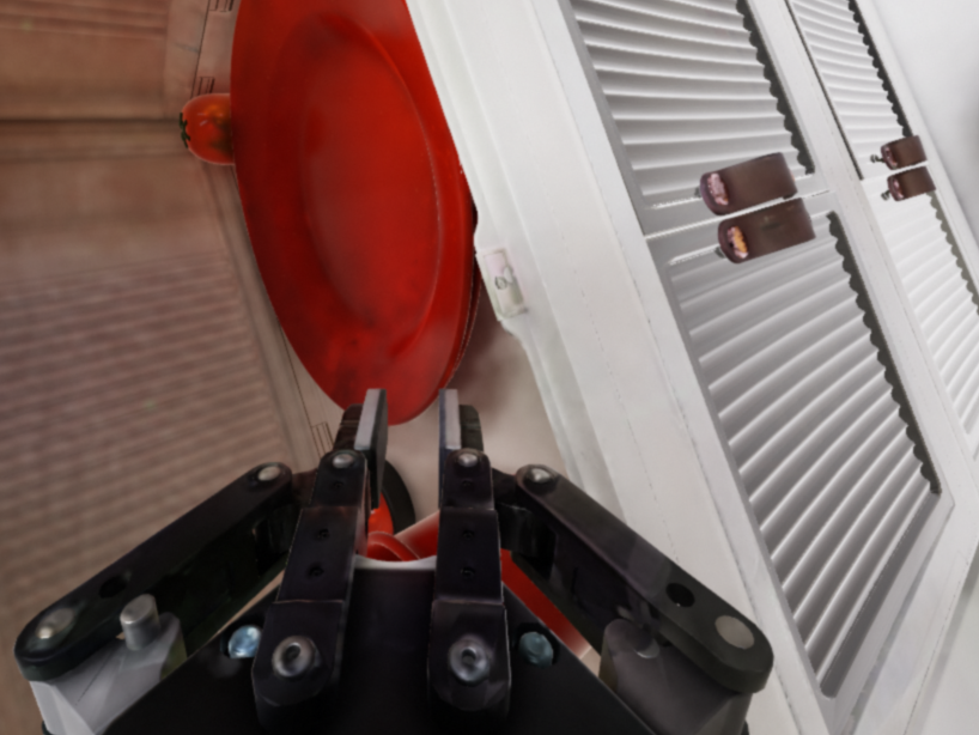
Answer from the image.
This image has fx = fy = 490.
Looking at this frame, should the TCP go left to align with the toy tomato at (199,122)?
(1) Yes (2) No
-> 1
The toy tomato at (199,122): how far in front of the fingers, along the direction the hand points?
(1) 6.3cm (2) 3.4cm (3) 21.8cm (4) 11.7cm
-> 3
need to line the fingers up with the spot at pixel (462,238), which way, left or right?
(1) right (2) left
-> 1
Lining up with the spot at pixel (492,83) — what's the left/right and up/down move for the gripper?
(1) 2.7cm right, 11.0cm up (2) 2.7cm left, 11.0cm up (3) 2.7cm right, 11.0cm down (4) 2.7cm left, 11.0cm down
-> 1
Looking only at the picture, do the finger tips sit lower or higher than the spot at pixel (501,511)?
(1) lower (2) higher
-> 2
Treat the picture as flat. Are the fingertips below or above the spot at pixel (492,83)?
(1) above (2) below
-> 2
